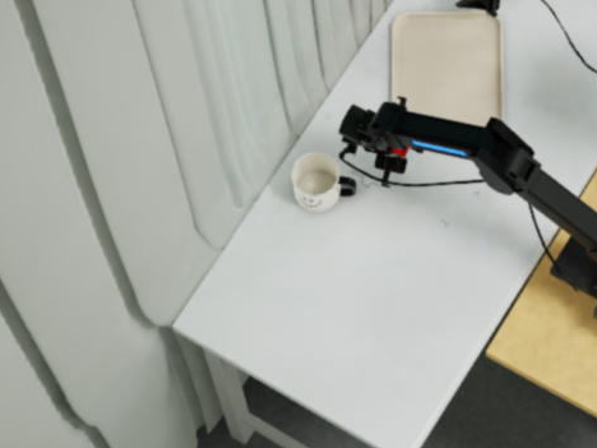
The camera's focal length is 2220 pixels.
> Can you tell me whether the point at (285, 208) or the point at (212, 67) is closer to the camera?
The point at (212, 67) is the nearer one.
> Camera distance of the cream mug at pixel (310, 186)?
The depth is 4.35 metres.
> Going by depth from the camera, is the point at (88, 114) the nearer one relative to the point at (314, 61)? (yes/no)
Yes
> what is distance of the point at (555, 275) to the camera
Depth: 4.15 metres.
